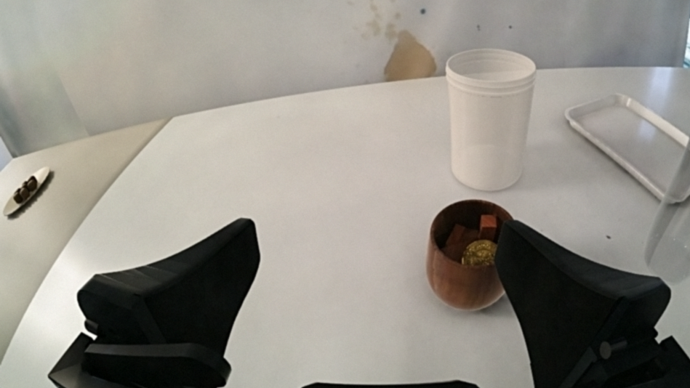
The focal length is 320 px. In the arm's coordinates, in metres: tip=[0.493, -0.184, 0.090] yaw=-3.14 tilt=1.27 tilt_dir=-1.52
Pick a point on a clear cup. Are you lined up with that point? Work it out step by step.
Clear cup: pixel (687, 232)
Spot straight below the gripper: (407, 360)
Error right in the picture ≈ 0.243 m
Error up in the picture ≈ 0.017 m
Picture right, in the arm's axes = (cos(yaw), sin(yaw)) = (cos(-3.14), sin(-3.14)) = (-1.000, -0.002)
Picture up, in the arm's axes = (-sin(yaw), cos(yaw)) = (0.002, -1.000)
Move = error right * picture right + error up * picture up = 0.243 * (-1.000, -0.002) + 0.017 * (0.002, -1.000) = (-0.243, -0.017) m
New position = tip + move = (0.493, -0.184) + (-0.243, -0.017) = (0.250, -0.201) m
Length of the move = sqrt((-0.243)^2 + (-0.017)^2) = 0.244 m
Lined up (within 0.02 m)? 0.244 >= 0.02, so no
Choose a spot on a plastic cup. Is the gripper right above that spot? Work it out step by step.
Plastic cup: pixel (482, 147)
Spot straight below the gripper: (407, 360)
Error right in the picture ≈ 0.096 m
Error up in the picture ≈ 0.186 m
Picture right, in the arm's axes = (cos(yaw), sin(yaw)) = (cos(-3.14), sin(-3.14)) = (-1.000, -0.002)
Picture up, in the arm's axes = (-sin(yaw), cos(yaw)) = (0.002, -1.000)
Move = error right * picture right + error up * picture up = 0.096 * (-1.000, -0.002) + 0.186 * (0.002, -1.000) = (-0.096, -0.186) m
New position = tip + move = (0.493, -0.184) + (-0.096, -0.186) = (0.397, -0.370) m
Length of the move = sqrt((-0.096)^2 + (-0.186)^2) = 0.209 m
Lined up (within 0.02 m)? 0.209 >= 0.02, so no
